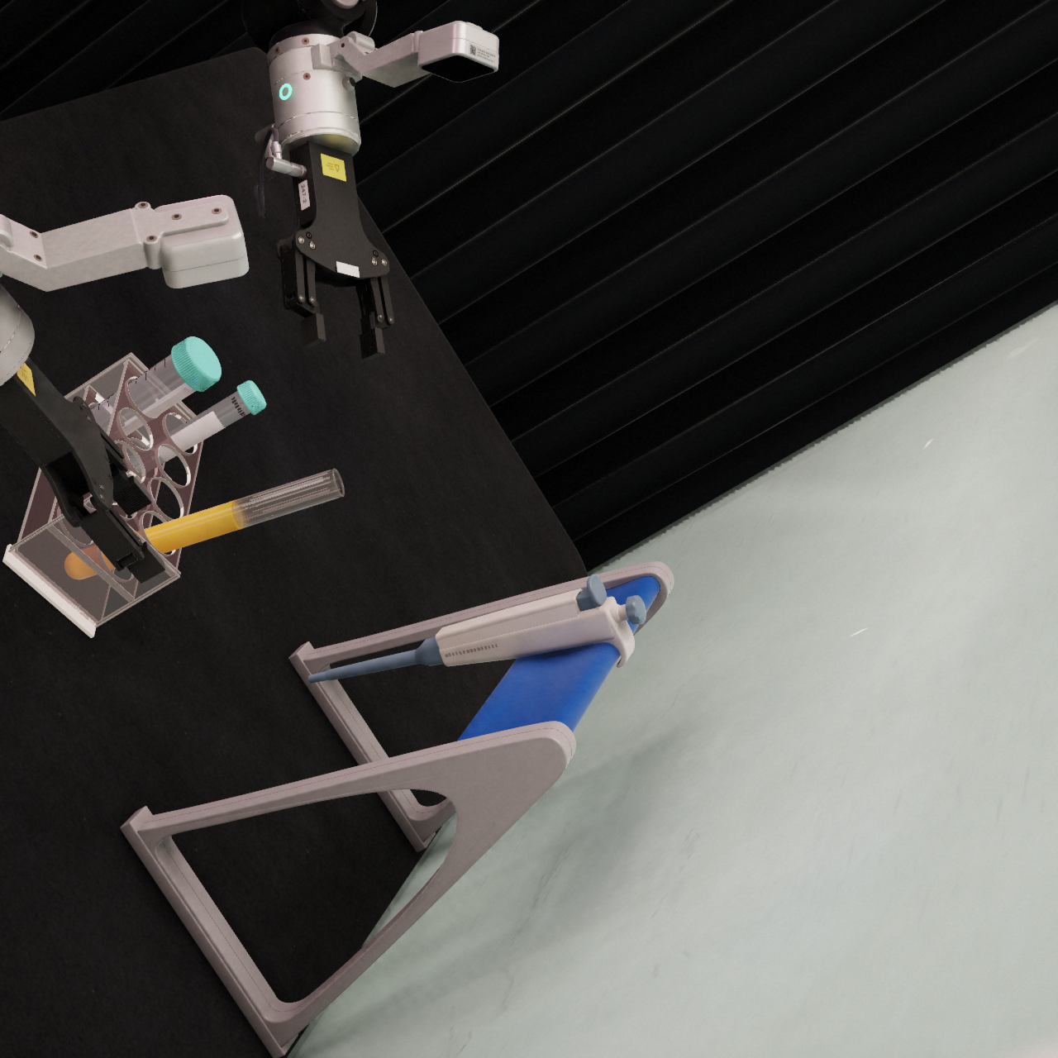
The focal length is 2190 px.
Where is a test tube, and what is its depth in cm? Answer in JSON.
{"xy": [172, 537], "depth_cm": 134.3}
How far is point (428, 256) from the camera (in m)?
2.19
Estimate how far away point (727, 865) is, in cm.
118.9
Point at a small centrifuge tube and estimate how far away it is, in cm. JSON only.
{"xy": [238, 410], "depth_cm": 142.8}
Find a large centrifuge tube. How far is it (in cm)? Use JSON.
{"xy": [159, 380], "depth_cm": 139.1}
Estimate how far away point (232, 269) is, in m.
1.08
